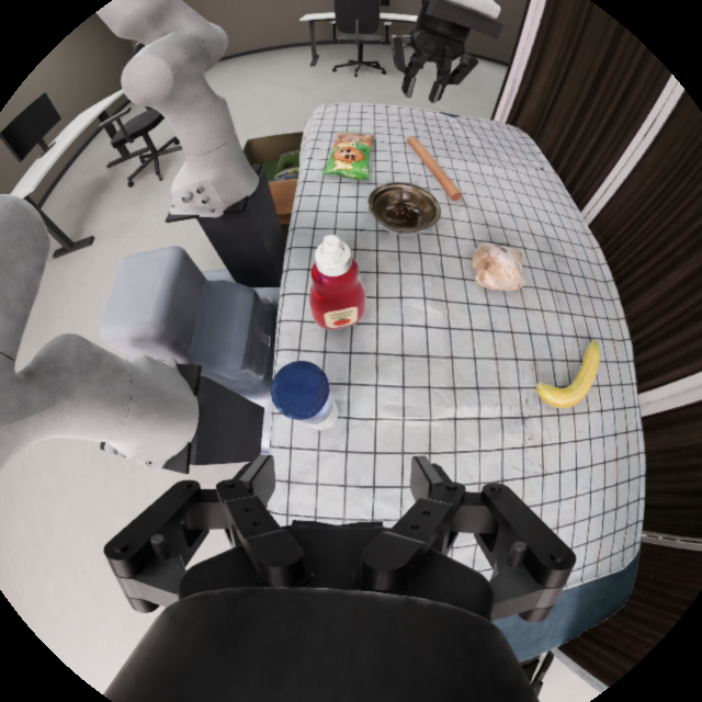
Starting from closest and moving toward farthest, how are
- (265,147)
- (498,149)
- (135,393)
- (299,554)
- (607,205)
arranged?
(299,554)
(135,393)
(607,205)
(498,149)
(265,147)

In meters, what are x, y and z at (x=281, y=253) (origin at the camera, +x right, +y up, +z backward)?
(-0.206, 0.287, -0.816)

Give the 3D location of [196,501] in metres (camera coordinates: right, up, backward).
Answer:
(-0.063, -0.061, -0.097)

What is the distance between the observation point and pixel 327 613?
2.6 centimetres

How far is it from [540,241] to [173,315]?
0.753 metres

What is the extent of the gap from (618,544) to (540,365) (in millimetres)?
403

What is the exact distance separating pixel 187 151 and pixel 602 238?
983 mm

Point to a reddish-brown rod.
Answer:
(430, 159)

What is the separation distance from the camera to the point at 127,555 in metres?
0.051

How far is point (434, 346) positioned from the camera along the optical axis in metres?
0.429

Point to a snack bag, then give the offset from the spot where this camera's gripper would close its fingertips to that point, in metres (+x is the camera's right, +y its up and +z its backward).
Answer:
(353,155), offset (0.011, 0.493, -0.385)

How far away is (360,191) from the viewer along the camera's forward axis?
1.768ft

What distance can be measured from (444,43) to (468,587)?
1.741 feet

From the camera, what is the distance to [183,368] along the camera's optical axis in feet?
1.358

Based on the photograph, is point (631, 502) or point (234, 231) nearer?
point (631, 502)

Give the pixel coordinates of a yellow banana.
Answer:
(548, 393)

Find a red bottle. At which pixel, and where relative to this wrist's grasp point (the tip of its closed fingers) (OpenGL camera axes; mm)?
(335, 303), offset (-15, 125, -198)

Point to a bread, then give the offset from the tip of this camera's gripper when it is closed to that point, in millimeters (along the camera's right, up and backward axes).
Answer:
(508, 267), offset (272, 210, -280)

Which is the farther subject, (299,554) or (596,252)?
(596,252)

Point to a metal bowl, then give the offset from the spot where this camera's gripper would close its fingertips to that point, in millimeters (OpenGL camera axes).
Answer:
[398, 197], offset (97, 363, -354)

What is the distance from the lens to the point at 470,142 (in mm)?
627

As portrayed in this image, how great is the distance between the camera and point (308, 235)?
49.4 centimetres

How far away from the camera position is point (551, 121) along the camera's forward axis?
0.536 m
